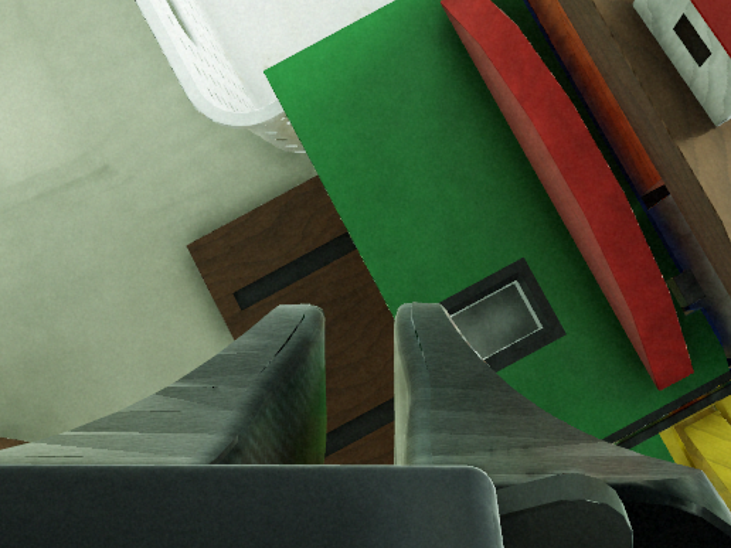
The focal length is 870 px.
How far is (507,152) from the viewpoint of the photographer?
0.22m

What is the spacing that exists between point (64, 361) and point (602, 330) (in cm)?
23.6

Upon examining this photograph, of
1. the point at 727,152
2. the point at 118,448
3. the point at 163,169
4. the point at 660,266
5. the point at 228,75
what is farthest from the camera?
the point at 163,169

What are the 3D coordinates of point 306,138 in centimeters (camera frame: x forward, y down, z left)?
(22.6, -3.5, 1.5)

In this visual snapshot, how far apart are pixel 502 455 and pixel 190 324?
0.30 metres

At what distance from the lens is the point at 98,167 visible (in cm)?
36.9

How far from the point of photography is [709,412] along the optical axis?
0.21 metres

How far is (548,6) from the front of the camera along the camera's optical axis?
214mm

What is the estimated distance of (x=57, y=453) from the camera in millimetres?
72

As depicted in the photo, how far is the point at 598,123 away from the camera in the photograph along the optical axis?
8.57 inches

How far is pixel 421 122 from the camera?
223mm

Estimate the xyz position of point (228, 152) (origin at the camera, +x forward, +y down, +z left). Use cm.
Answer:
(36.3, -5.0, 5.6)

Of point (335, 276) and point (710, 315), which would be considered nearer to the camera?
point (710, 315)

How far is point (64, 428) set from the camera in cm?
36.1

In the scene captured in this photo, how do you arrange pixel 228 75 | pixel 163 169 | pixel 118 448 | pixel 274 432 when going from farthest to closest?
pixel 163 169 > pixel 228 75 > pixel 274 432 > pixel 118 448

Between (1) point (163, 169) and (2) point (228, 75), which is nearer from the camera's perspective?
(2) point (228, 75)

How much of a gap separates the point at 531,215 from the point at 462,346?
0.390ft

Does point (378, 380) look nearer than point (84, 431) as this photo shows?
No

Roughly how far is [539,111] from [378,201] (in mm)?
50

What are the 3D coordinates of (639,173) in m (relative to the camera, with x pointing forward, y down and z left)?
(0.212, -0.025, -0.068)

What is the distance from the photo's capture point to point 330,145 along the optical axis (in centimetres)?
22.5

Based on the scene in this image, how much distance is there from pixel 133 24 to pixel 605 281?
0.25 metres

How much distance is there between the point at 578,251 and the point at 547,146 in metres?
0.04
